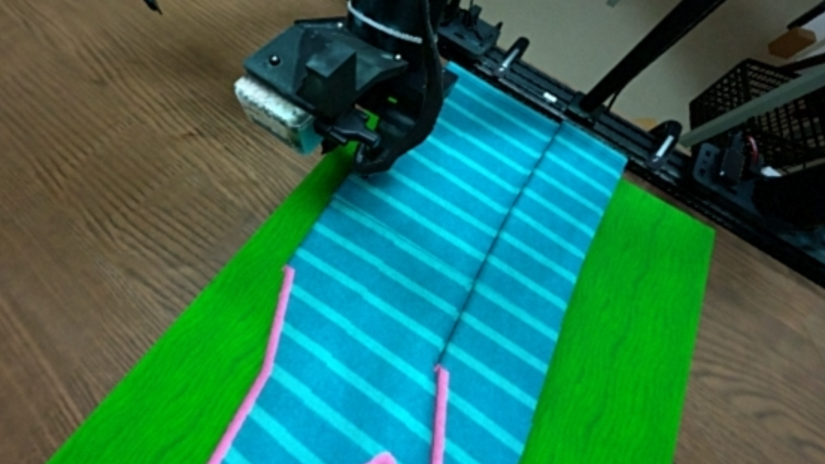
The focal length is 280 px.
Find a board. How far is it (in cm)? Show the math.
Position in the image: (609, 391)
Edges: (559, 332), (689, 373)
Span in the image = √((689 − 559)² + (373 − 332)²) = 136 px
Real span ≈ 10.7 cm
Depth = focal length × real span ÷ span in the image = 280 × 10.7 ÷ 136 = 22.0 cm
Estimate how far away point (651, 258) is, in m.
0.262
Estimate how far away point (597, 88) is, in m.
0.360
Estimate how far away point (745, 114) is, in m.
1.125
